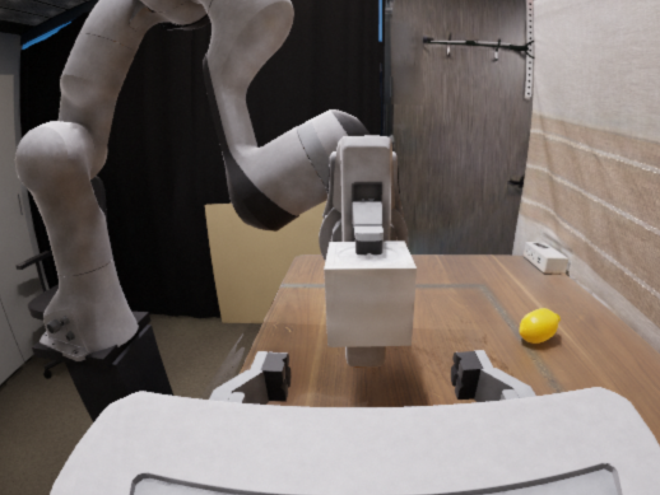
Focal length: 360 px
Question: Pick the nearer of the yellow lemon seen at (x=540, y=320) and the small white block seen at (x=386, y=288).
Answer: the small white block

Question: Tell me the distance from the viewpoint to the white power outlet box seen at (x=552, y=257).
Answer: around 800 mm

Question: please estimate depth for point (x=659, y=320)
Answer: around 451 mm

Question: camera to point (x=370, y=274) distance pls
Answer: around 204 mm

